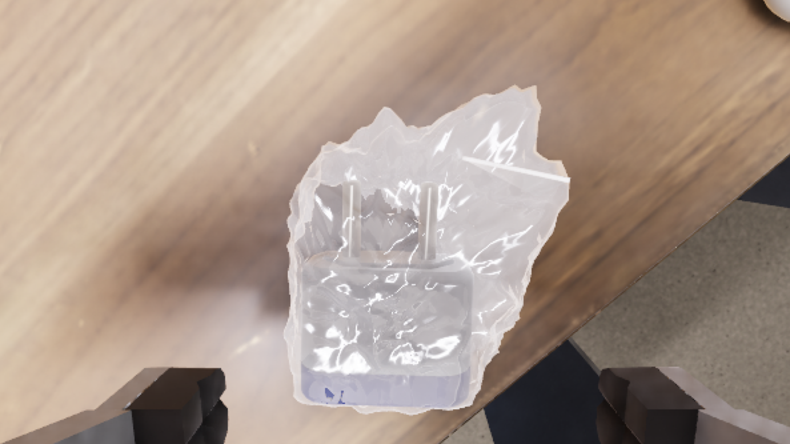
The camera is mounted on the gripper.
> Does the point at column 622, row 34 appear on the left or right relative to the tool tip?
Right, no doubt.
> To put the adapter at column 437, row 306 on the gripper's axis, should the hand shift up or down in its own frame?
Move the gripper up.
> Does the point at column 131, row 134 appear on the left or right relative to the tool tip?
Left, no doubt.
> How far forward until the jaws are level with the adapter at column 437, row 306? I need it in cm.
Looks like 0.9 centimetres.
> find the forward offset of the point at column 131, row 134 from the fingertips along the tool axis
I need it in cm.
It's 3.4 centimetres.
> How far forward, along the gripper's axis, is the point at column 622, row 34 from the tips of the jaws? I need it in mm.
Close to 34 millimetres.
